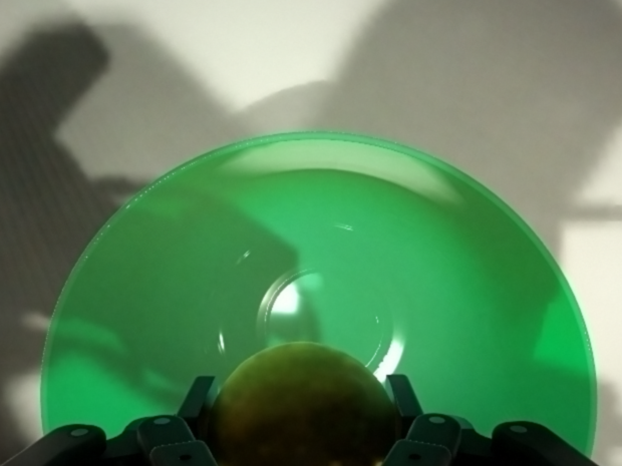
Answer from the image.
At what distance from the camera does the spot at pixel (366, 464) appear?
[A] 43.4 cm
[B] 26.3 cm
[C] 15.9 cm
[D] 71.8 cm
C
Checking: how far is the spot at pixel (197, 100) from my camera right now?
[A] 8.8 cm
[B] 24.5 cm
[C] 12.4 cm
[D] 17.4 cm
B
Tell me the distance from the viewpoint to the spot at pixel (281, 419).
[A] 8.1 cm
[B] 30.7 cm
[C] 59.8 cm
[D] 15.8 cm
D
